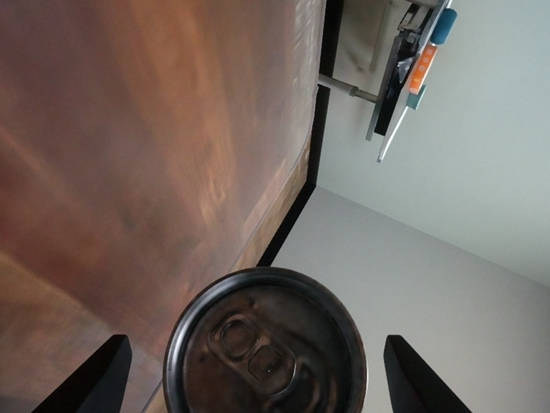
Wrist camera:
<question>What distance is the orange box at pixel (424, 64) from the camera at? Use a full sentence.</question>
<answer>Measured from the camera, the orange box at pixel (424, 64) is 169.0 centimeters away.</answer>
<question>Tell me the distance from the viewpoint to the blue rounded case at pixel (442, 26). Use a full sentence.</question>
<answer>The camera sees the blue rounded case at pixel (442, 26) at a depth of 164.4 centimeters.</answer>
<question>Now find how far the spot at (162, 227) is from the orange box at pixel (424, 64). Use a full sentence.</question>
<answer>Going straight from the orange box at pixel (424, 64) to the spot at (162, 227) covers 168.1 centimeters.</answer>
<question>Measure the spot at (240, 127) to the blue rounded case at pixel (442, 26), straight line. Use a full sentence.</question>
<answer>The 3D distance between the spot at (240, 127) and the blue rounded case at pixel (442, 26) comes to 163.0 centimeters.</answer>
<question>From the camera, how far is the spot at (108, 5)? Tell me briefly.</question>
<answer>The spot at (108, 5) is at a depth of 15.6 centimeters.</answer>
